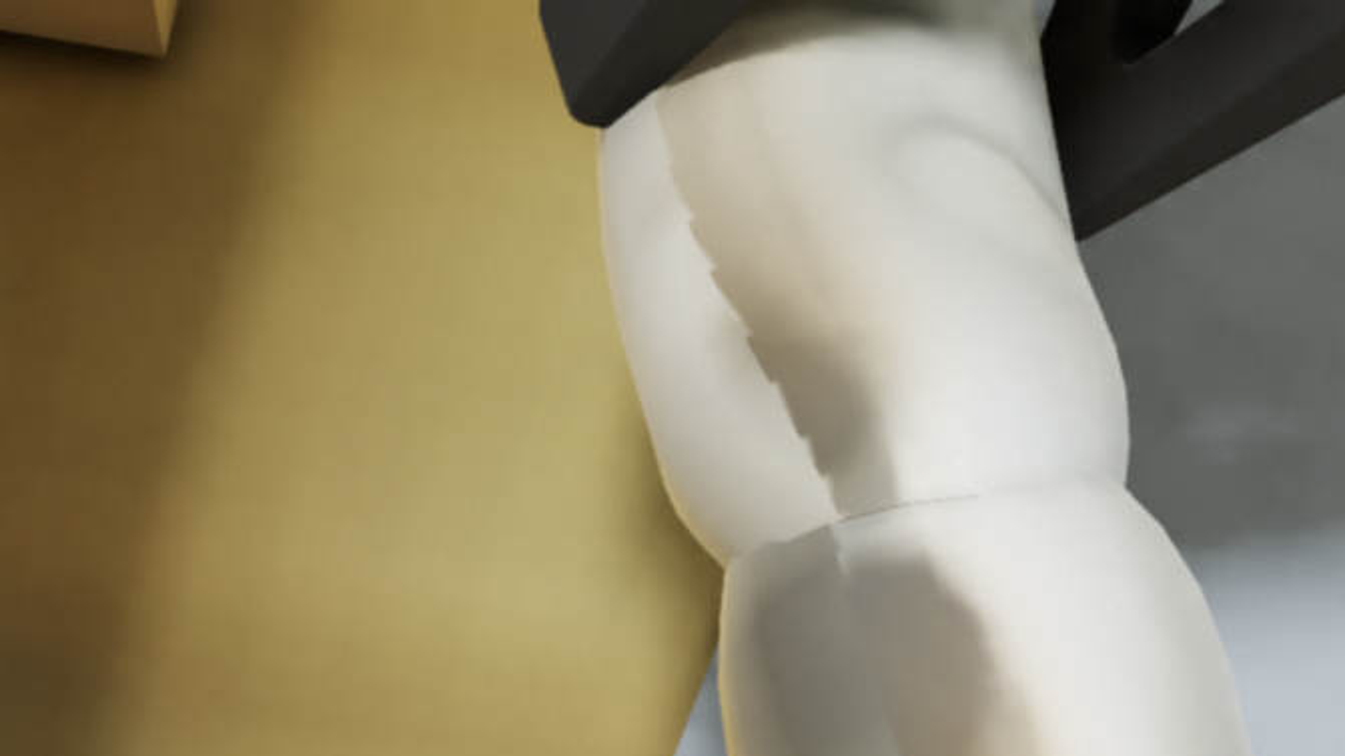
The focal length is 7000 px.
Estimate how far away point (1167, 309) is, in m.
0.671
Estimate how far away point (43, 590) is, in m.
0.652
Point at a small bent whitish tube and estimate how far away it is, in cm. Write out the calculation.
Position in the image: (786, 347)
Edges: (723, 591), (1126, 472)
Size in pixels = sqrt((1126 - 723)**2 + (591 - 472)**2) = 420 px
True size ~ 3.1 cm
Distance from the camera = focal length * true size / size in pixels = 7000 * 3.1 / 420 = 51.7 cm
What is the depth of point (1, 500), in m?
0.656
